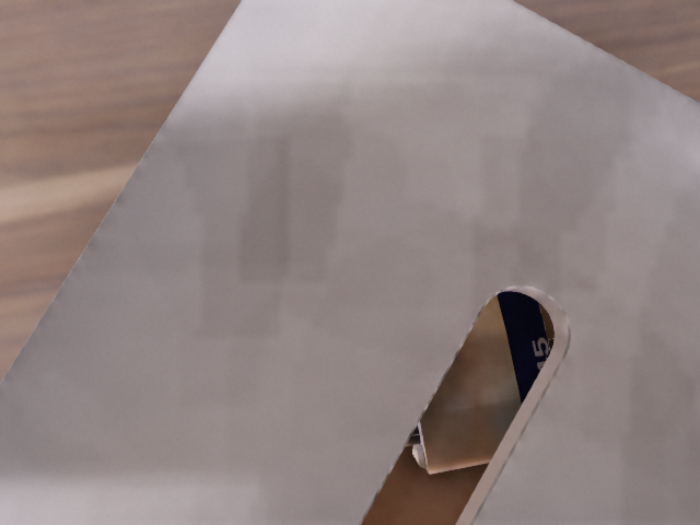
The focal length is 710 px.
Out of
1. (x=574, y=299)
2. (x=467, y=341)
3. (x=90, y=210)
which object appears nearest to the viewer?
(x=574, y=299)

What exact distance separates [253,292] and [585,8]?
0.183m

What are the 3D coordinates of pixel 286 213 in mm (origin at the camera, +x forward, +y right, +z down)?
(127, -11, -9)

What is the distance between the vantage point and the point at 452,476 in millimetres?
217

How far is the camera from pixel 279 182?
12.8 cm

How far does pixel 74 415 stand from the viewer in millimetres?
124

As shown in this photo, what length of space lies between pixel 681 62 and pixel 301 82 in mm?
172

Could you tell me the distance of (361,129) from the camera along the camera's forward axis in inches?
5.07

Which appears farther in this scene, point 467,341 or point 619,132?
point 467,341

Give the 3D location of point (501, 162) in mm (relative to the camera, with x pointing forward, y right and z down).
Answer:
(128, 27, -18)

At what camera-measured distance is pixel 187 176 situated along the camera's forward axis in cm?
12.8

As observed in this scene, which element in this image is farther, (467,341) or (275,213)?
(467,341)

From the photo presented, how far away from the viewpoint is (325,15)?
5.16 inches

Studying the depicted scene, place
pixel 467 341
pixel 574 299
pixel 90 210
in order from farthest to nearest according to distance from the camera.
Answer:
pixel 90 210 > pixel 467 341 > pixel 574 299

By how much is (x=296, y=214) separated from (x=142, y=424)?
4.5cm

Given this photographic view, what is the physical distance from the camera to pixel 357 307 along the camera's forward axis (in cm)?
12.5

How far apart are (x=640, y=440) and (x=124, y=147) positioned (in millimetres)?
189

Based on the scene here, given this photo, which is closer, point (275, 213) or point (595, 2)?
point (275, 213)

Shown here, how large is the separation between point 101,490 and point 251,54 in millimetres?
81

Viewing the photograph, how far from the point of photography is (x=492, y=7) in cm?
13.1

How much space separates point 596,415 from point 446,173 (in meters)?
0.050

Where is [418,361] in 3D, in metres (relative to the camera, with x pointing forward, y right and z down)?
(0.124, 0.012, 0.017)

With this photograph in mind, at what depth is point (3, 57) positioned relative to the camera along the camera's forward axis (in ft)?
0.813
